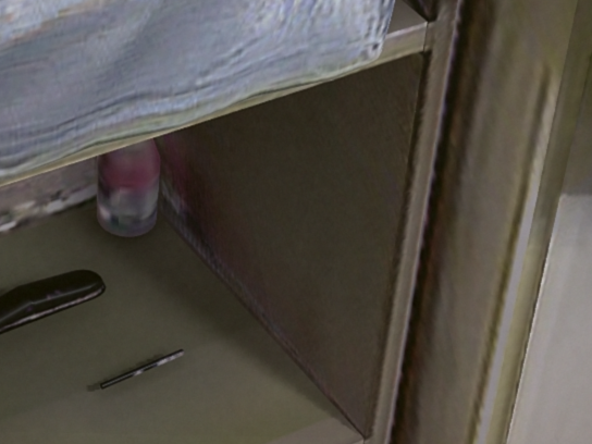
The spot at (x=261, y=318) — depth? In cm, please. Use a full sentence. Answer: The distance from the camera to the spot at (x=261, y=318) is 127.2 cm.
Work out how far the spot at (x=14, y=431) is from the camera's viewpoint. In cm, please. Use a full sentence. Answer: In this image, the depth of the spot at (x=14, y=431) is roughly 119.0 cm.
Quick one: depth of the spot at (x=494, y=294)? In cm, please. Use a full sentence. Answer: The z-distance from the camera to the spot at (x=494, y=294) is 108.9 cm.
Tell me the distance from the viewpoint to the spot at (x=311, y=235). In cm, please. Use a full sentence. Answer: The estimated depth of the spot at (x=311, y=235) from the camera is 118.2 cm.
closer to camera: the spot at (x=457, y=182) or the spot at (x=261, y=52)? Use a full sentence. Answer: The spot at (x=457, y=182) and the spot at (x=261, y=52) differ in depth, and the closer of them is the spot at (x=261, y=52).
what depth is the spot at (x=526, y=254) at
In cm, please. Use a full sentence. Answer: Seen from the camera, the spot at (x=526, y=254) lies at a depth of 105.2 cm.
